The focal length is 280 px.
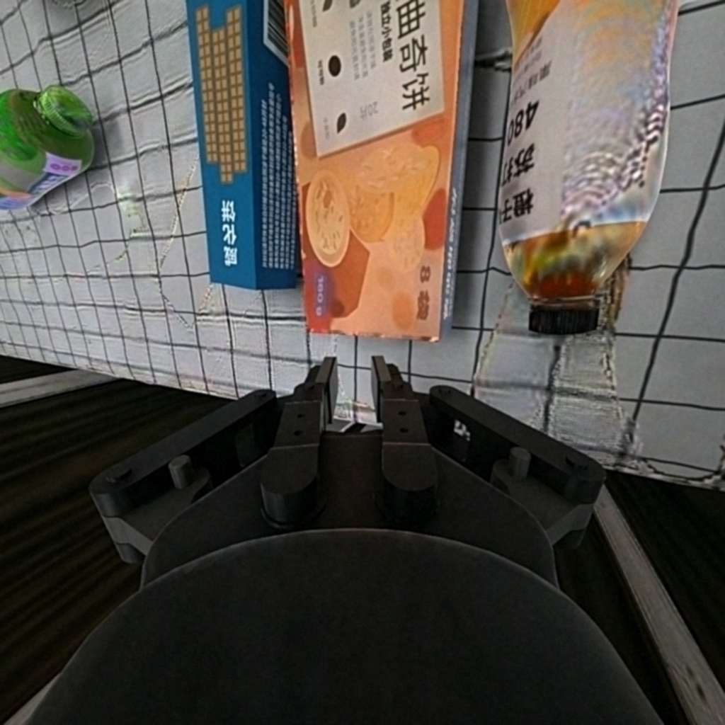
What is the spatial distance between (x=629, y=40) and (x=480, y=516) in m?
0.162

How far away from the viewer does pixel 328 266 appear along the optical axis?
0.172 meters

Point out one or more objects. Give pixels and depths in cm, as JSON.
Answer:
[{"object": "orange drink bottle", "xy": [568, 81], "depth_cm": 10.4}]

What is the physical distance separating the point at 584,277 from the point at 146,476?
0.178 metres

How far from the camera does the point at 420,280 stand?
0.498ft

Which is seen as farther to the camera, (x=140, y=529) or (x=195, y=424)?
(x=195, y=424)

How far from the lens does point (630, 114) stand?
3.86 inches

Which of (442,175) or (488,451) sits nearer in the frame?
(488,451)

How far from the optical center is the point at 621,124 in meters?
0.099

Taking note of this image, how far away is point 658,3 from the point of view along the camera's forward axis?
9.4 centimetres

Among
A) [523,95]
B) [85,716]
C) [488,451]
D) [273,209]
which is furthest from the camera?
[273,209]

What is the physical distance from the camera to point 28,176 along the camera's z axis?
281 millimetres

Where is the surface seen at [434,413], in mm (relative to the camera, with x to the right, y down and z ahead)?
(28, 20, 110)

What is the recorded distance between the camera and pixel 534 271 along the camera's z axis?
135 millimetres

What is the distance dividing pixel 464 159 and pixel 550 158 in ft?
0.229

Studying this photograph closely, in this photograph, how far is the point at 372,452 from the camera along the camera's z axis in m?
0.079

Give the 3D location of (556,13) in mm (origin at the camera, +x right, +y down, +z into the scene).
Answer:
(72, -130, 104)

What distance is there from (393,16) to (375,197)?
2.90 inches
